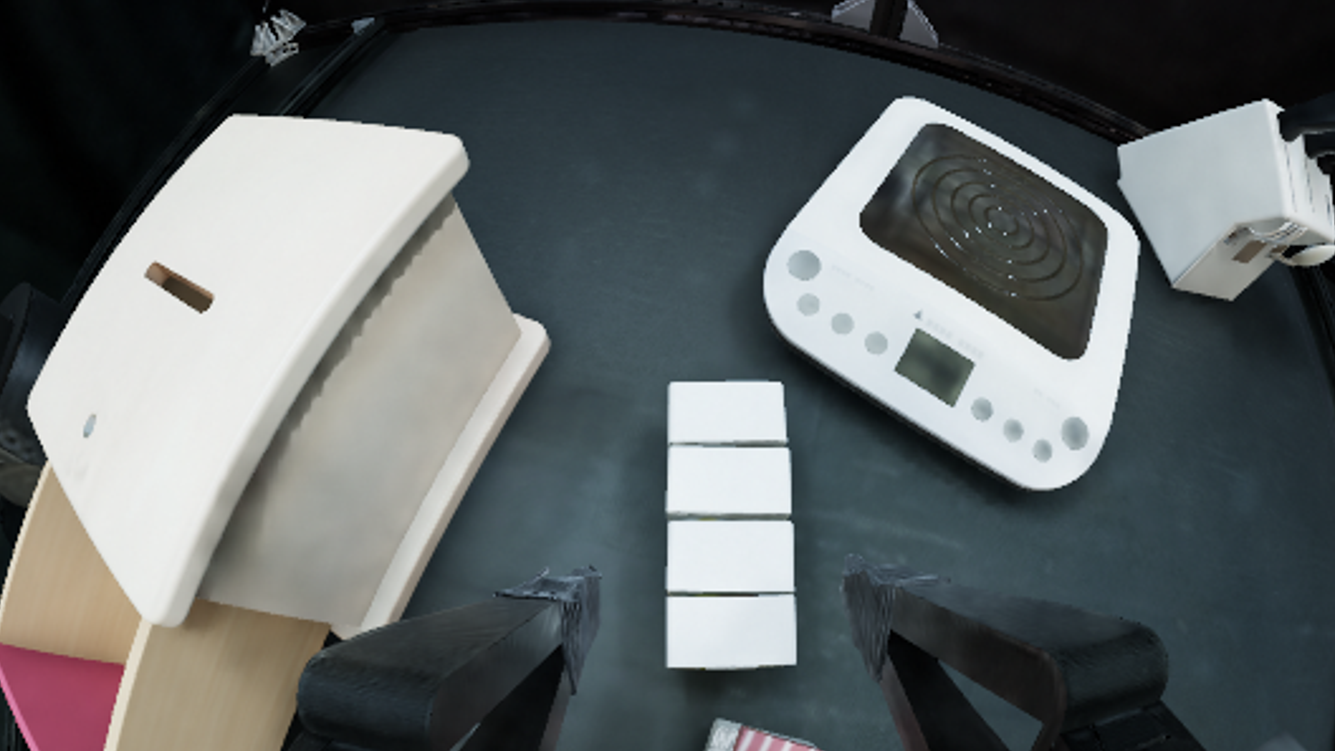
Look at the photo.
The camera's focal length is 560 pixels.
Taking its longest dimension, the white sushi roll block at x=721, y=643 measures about 3.6 centimeters.
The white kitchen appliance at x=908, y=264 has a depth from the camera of 20.4 centimeters.
